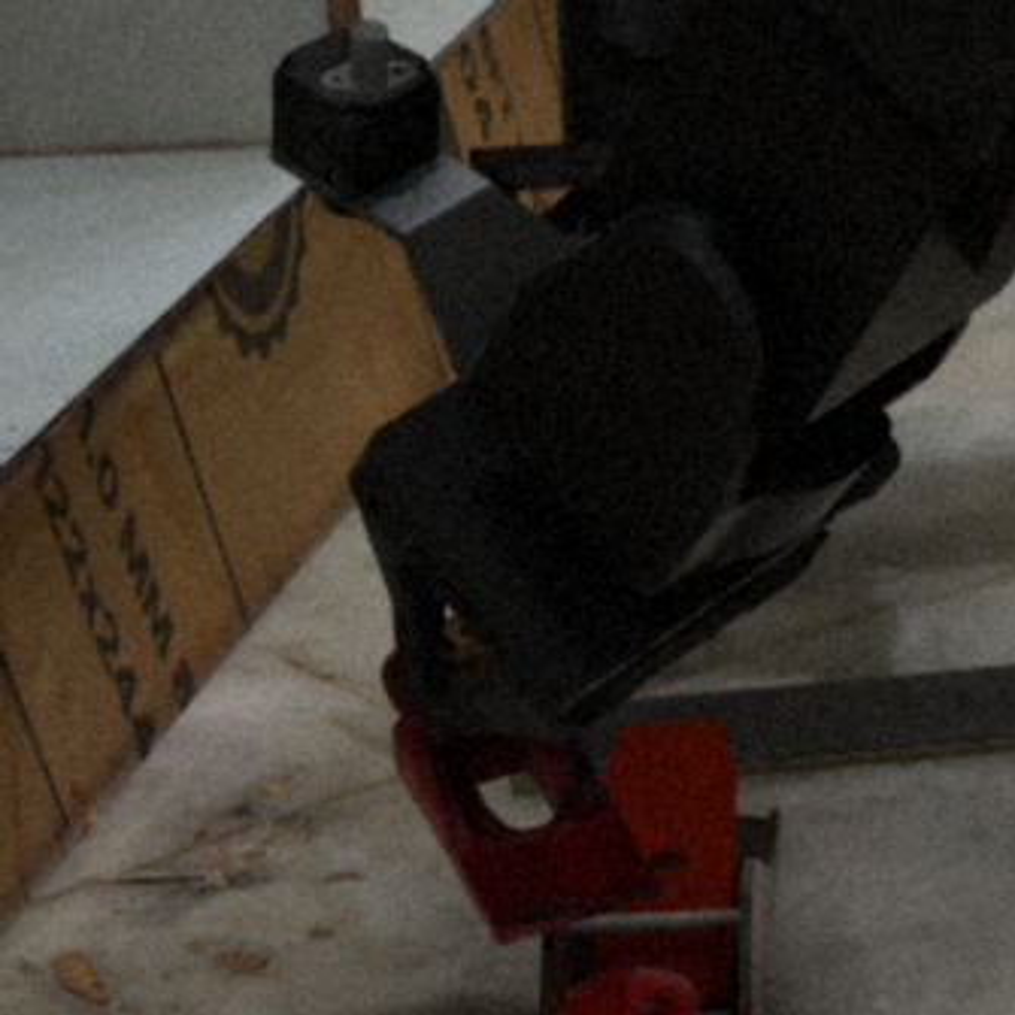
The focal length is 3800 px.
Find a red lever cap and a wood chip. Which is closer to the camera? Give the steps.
Red lever cap: at (592, 837), depth ≈ 81.0 cm
Wood chip: at (83, 977), depth ≈ 93.7 cm
Compare the depths: 81.0 < 93.7
Closer: red lever cap
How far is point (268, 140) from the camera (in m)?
1.27
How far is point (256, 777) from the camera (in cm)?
105.2
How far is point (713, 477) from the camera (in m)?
0.68
